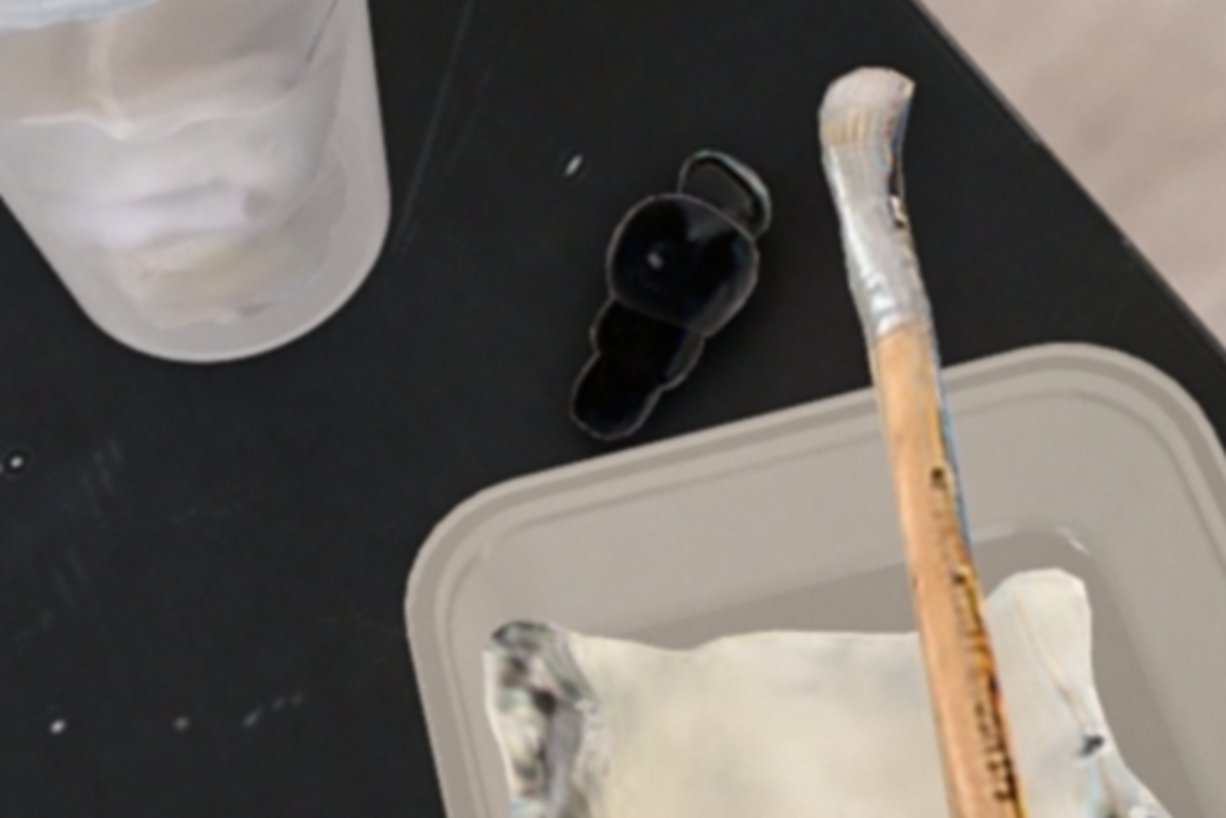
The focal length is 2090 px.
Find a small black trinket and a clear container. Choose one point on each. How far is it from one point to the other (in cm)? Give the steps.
Small black trinket: pixel (665, 244), depth ≈ 35.3 cm
Clear container: pixel (228, 225), depth ≈ 33.5 cm
Difference across the image ≈ 7.2 cm
Depth difference = 35.3 - 33.5 = 1.8 cm
Distance = √(difference across the image² + depth difference²) = √(7.2² + 1.8²) = 7.4 cm
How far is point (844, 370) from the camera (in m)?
0.356
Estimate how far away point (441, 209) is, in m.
0.387
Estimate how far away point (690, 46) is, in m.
0.398
